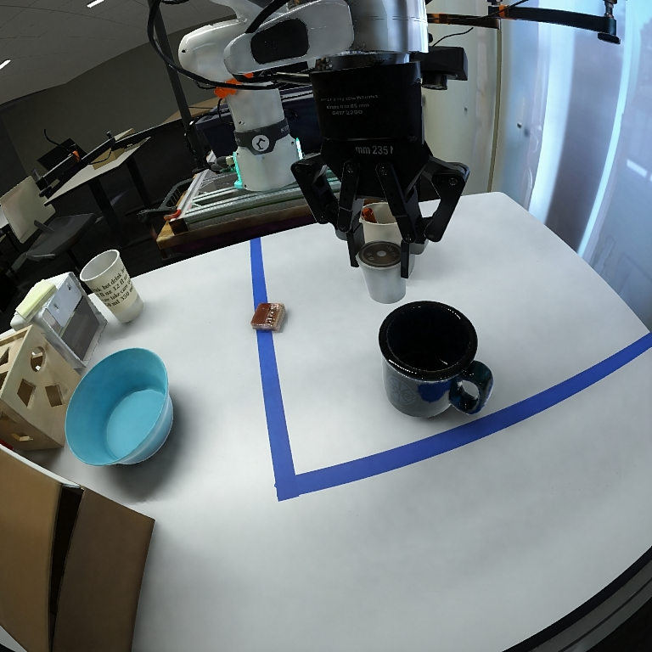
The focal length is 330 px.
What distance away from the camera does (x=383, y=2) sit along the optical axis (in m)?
0.111

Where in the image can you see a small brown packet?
(274, 313)

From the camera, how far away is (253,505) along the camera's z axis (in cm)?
31.5

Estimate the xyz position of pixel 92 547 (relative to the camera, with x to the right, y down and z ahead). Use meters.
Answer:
(-0.219, 0.208, 0.203)

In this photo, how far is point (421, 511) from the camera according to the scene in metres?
0.289

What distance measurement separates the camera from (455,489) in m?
0.298

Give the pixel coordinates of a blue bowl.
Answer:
[132, 422]

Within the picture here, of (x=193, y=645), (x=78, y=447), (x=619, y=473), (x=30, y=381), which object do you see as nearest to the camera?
(x=193, y=645)

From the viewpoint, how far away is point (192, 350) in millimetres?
480

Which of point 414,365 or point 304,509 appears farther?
point 414,365

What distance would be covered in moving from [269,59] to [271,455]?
1.200 ft

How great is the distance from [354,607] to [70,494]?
1.296 ft

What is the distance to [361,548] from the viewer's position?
0.895 feet

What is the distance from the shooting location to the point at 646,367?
0.331 metres

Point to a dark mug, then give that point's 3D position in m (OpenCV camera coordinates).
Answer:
(412, 383), at (0.084, 0.056, 0.310)

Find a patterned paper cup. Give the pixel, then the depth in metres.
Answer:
[117,288], 0.498 metres

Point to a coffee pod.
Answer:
(373, 258)

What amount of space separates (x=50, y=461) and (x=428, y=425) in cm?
56.6

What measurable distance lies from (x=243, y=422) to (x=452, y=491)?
25.7cm

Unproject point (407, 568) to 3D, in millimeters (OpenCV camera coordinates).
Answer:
(79, 235, 251)

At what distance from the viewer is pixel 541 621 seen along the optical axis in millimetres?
177

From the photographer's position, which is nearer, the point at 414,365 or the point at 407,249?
the point at 407,249
